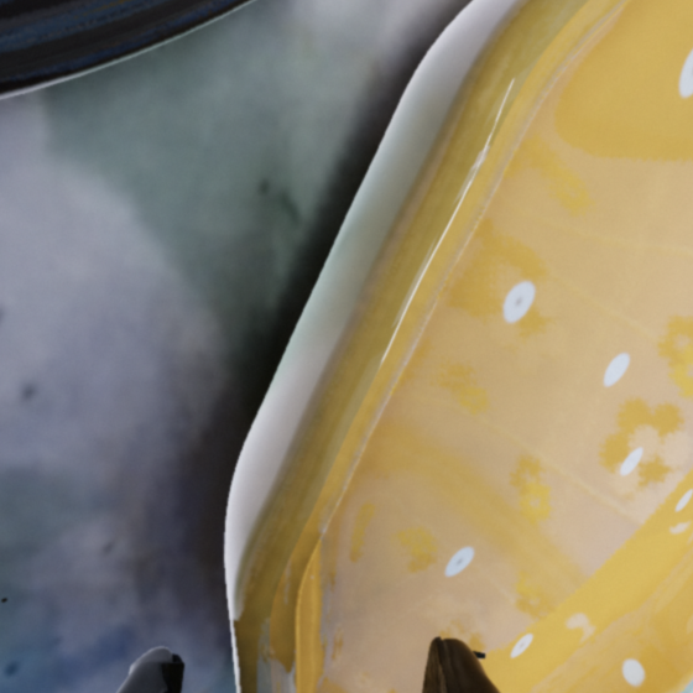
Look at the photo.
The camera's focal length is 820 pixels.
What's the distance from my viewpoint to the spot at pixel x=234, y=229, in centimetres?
8.5cm
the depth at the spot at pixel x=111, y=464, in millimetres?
90mm
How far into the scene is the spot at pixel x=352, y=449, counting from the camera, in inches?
2.8in
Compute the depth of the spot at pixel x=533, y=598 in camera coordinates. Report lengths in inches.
6.1in
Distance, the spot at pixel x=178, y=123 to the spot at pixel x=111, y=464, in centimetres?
3.8cm
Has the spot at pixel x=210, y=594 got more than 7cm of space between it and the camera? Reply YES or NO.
YES
